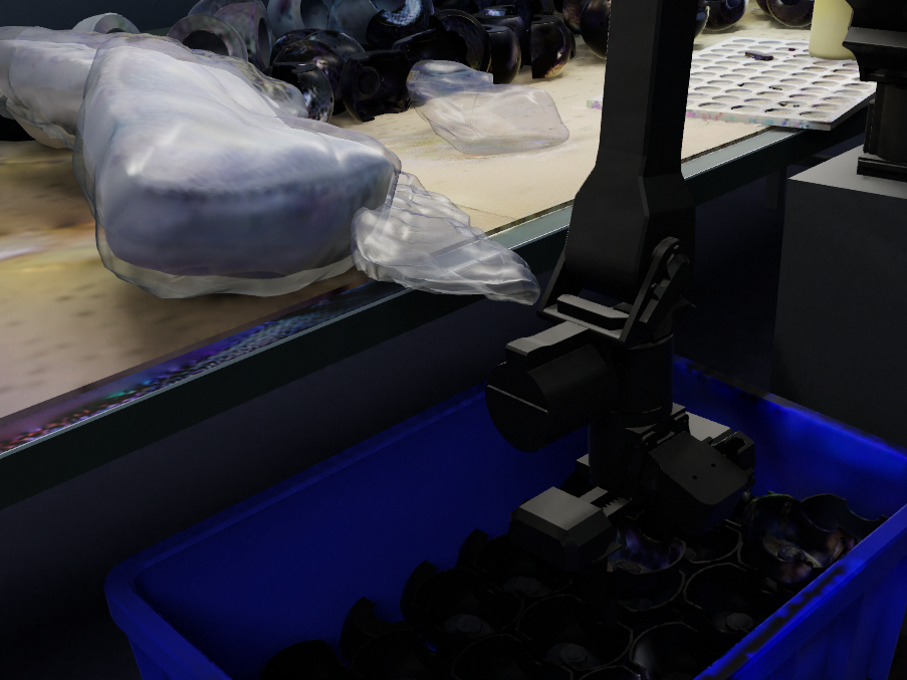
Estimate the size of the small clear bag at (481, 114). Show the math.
Physical size ≈ 14.5 cm
Endpoints: (407, 90), (564, 141)
Size in pixels = sqrt((564 - 407)^2 + (141 - 90)^2) = 165 px
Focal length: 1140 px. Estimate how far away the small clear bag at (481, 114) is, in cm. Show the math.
Distance = focal length * physical size / size in pixels = 1140 * 14.5 / 165 = 100.2 cm
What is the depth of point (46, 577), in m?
1.753
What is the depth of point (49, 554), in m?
1.806
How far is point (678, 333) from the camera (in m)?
2.485
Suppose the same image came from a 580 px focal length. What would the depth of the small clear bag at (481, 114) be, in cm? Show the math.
Distance = focal length * physical size / size in pixels = 580 * 14.5 / 165 = 51.0 cm
